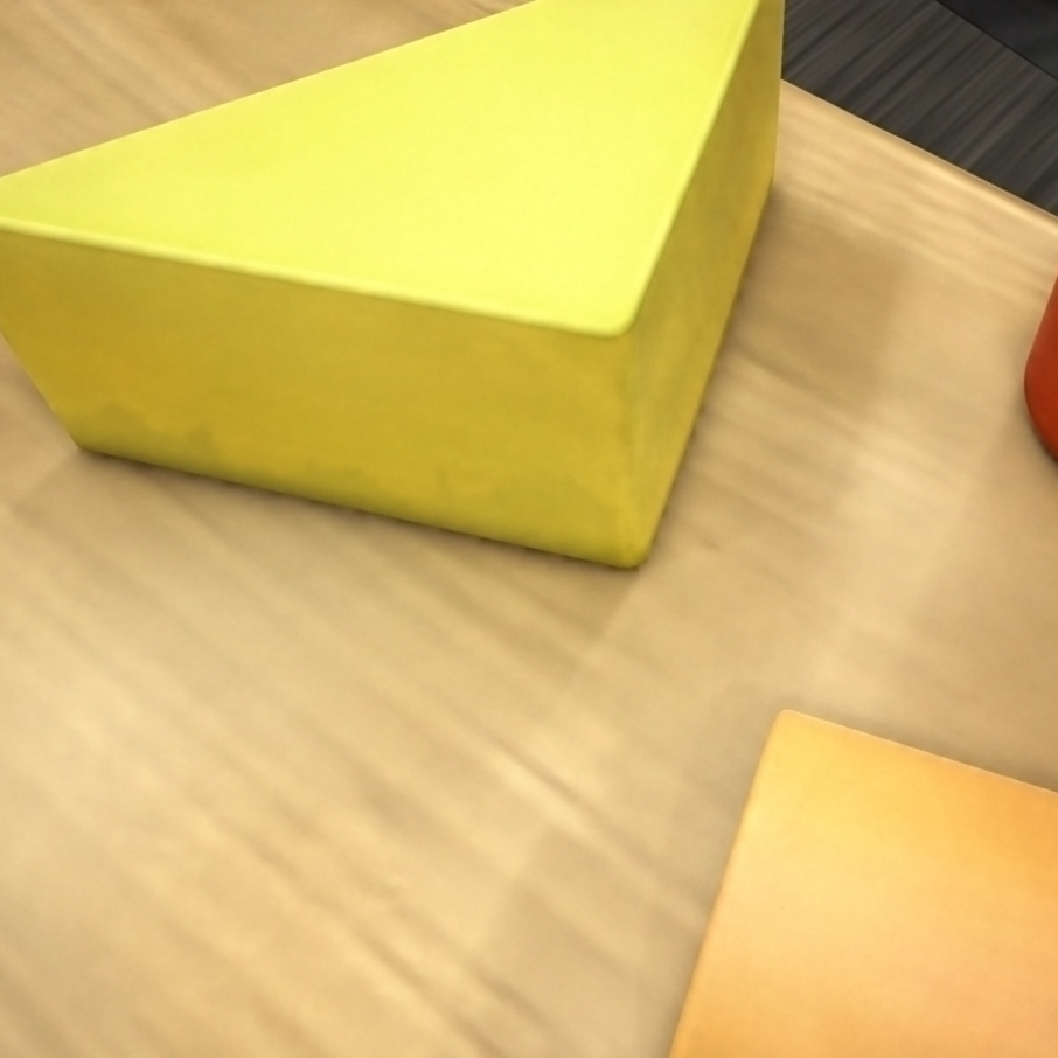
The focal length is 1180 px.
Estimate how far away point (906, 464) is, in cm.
14.8
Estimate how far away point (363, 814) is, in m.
0.122
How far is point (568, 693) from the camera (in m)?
0.130
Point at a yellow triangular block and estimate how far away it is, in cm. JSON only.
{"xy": [555, 361], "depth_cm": 11.1}
